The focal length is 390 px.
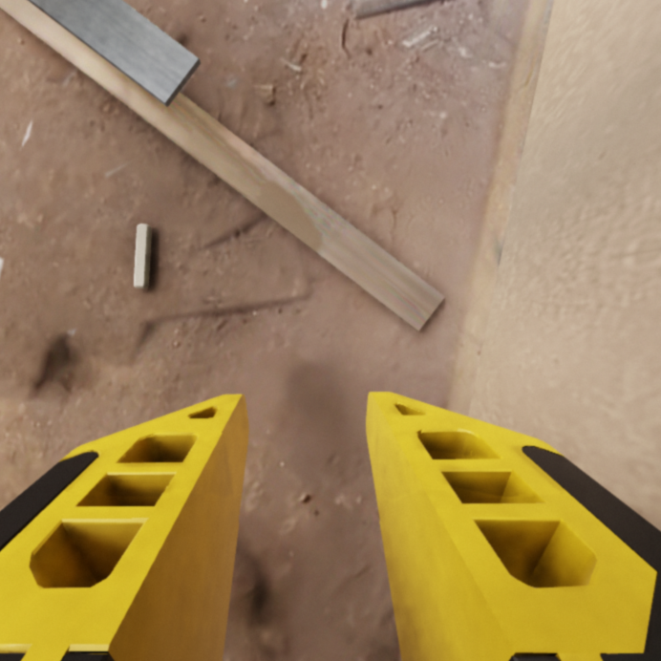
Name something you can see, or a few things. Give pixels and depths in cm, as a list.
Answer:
- grey metal strip (156,63): 14.9 cm
- long thin brown bar (206,131): 20.0 cm
- white chalk stick (139,272): 19.9 cm

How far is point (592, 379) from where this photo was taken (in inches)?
5.73

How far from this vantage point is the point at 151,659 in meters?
0.04

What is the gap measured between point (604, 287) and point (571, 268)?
0.80 inches

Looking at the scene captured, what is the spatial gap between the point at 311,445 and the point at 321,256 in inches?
4.08

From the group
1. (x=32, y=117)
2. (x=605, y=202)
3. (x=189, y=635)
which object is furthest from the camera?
(x=32, y=117)

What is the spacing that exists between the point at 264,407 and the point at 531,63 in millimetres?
241

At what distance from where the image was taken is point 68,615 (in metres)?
0.04

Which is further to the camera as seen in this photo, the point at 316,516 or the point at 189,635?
the point at 316,516

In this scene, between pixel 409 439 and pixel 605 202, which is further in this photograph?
pixel 605 202

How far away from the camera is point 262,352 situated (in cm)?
21.3

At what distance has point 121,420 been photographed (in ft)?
0.68

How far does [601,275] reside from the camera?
0.491 feet

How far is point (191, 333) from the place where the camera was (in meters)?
0.21

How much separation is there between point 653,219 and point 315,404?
159 mm

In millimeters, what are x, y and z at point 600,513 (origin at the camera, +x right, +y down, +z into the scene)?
(34, 23, 55)

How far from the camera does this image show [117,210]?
0.20m

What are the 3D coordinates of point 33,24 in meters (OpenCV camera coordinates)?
(-0.164, -0.168, 0.187)
